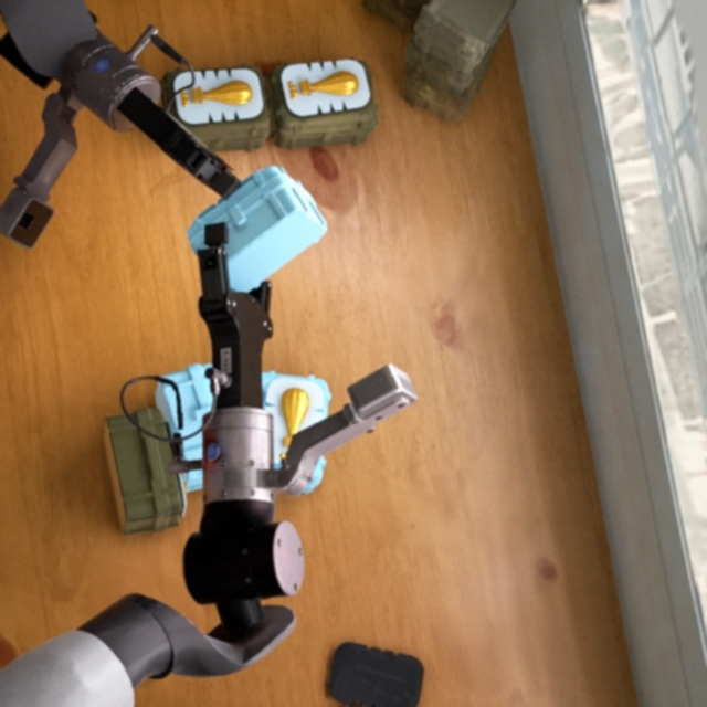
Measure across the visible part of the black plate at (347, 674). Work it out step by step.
Physical size ≈ 8.0 cm
Opposite edges: (330, 669), (421, 685)
Size in the image = √((421 − 330)² + (685 − 669)²) = 92 px
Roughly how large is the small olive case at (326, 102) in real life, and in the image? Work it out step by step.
Physical size ≈ 9.7 cm
Opposite edges: (269, 106), (374, 99)
Size in the image = √((374 − 269)² + (106 − 99)²) = 105 px
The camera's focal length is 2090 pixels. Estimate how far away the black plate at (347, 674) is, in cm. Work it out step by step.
Depth = focal length × physical size ÷ size in the image = 2090 × 8.0 ÷ 92 = 181.7 cm
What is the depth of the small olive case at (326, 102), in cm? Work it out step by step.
Depth = focal length × physical size ÷ size in the image = 2090 × 9.7 ÷ 105 = 193.1 cm
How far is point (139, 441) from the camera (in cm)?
176.4
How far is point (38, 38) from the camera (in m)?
1.757
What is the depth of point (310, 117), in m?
1.915
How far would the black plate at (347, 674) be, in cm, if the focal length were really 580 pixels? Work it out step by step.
Depth = focal length × physical size ÷ size in the image = 580 × 8.0 ÷ 92 = 50.4 cm
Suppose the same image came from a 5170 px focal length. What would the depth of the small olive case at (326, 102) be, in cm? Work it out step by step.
Depth = focal length × physical size ÷ size in the image = 5170 × 9.7 ÷ 105 = 477.6 cm
